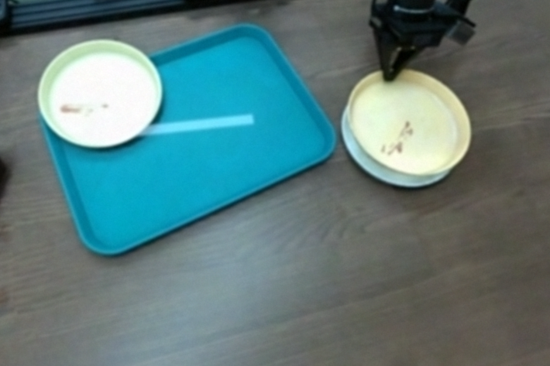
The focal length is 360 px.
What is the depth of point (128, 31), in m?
0.658
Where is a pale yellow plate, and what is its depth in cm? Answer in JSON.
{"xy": [98, 85], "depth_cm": 58.1}
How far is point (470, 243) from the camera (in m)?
0.523
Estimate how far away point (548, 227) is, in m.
0.537
